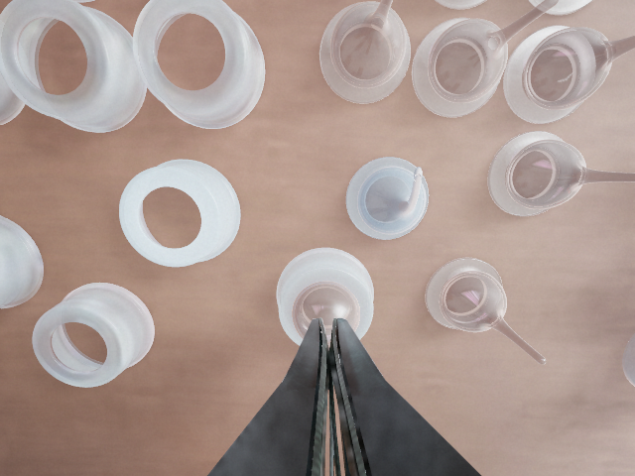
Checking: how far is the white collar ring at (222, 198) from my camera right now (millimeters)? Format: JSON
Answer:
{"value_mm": 117}
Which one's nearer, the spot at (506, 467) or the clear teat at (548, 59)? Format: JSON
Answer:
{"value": "clear teat at (548, 59)"}
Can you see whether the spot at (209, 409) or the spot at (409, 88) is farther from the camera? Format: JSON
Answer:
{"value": "spot at (209, 409)"}
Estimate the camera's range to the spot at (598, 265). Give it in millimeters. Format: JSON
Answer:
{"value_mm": 136}
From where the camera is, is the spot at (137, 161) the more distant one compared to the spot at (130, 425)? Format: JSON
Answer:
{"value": false}
